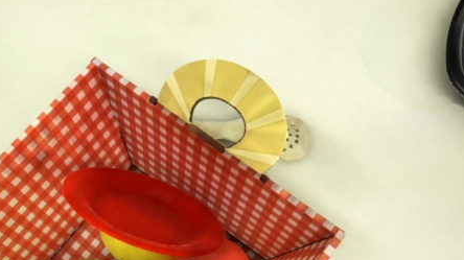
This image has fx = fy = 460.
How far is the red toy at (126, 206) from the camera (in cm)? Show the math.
Real size ≈ 10.2 cm
Opposite edges: (62, 185), (225, 239)
Size in pixels = √((225 − 62)² + (239 − 185)²) = 172 px
Depth = focal length × real size ÷ size in pixels = 460 × 10.2 ÷ 172 = 27.3 cm
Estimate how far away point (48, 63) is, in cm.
39.9
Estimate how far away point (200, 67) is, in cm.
26.2
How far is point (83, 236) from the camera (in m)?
0.348
